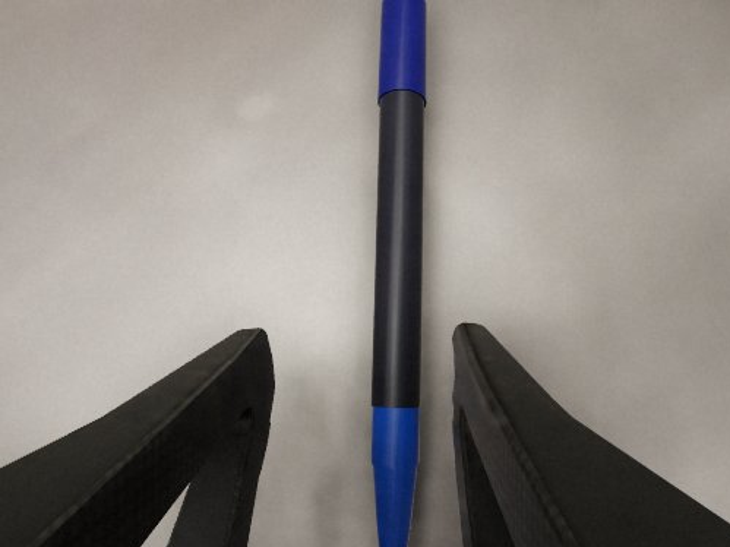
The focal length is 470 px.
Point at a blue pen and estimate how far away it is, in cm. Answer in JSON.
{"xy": [405, 51], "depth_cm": 10.8}
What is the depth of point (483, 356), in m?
0.071
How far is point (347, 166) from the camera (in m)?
0.117
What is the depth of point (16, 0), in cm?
12.8
